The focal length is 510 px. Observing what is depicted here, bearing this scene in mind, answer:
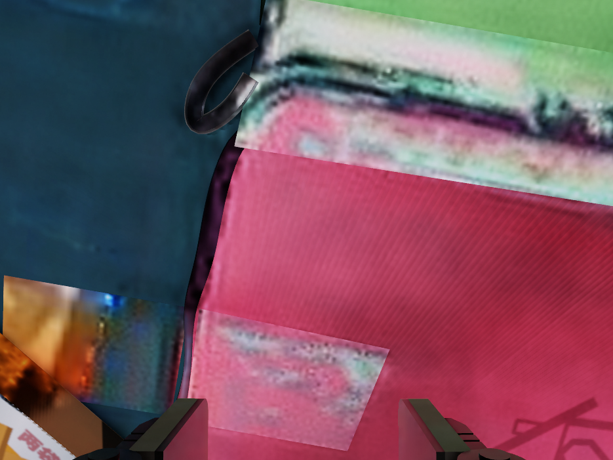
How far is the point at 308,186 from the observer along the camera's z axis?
0.20 m

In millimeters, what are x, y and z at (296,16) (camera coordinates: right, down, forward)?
(-4, -79, 188)

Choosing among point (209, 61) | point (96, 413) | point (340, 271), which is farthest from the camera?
point (96, 413)

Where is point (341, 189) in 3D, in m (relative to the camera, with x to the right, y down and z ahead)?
(0.014, -0.016, 0.204)

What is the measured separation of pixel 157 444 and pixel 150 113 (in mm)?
139

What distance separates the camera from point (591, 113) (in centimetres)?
19.5

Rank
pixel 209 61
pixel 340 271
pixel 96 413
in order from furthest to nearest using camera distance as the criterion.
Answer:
pixel 96 413 → pixel 340 271 → pixel 209 61

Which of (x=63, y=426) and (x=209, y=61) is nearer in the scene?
(x=209, y=61)

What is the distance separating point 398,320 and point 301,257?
5.0 centimetres

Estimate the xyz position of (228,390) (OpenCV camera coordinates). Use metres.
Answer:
(-0.035, 0.071, 0.226)

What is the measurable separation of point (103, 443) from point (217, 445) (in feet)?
0.16

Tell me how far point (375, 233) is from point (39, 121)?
141 mm

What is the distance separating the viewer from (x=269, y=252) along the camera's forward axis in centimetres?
21.0

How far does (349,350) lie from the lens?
221 mm

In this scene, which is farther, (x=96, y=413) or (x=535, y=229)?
(x=96, y=413)

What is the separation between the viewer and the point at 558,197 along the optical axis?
0.20 m

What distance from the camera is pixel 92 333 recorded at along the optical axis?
0.22m

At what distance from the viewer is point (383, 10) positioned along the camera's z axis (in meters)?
0.19

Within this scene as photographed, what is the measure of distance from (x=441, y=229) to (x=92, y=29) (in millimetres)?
156

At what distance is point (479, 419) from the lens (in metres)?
0.23

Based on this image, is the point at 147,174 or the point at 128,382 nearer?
the point at 147,174

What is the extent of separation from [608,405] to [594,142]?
0.387 feet

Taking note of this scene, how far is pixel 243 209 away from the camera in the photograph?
206 mm
